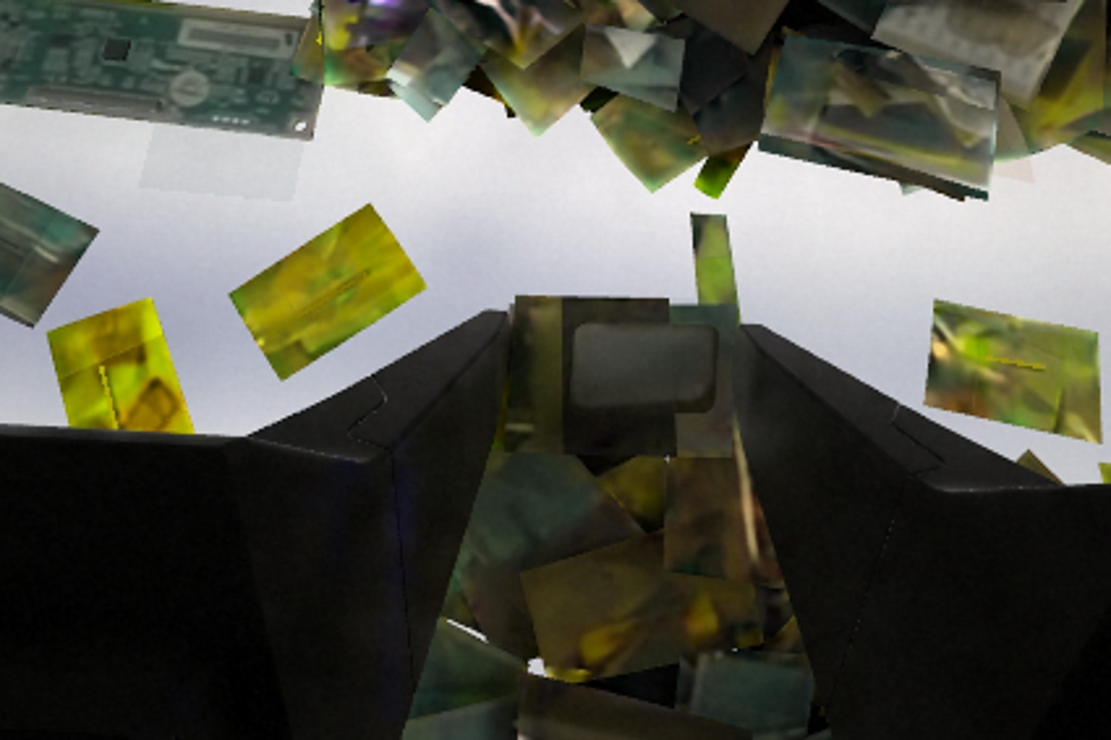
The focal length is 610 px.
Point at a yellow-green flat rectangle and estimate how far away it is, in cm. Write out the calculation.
Pixel: (335, 286)
Edge pixels: (253, 338), (399, 244)
Size in pixels = √((399 − 253)² + (338 − 244)²) = 174 px
Real size ≈ 4.2 cm
Distance = focal length × real size ÷ size in pixels = 610 × 4.2 ÷ 174 = 14.7 cm
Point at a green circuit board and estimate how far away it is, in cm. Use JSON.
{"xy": [179, 48], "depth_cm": 16.5}
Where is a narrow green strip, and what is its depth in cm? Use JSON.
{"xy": [717, 247], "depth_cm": 15.7}
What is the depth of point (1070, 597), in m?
0.042
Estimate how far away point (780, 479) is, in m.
0.087
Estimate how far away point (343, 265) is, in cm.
15.4
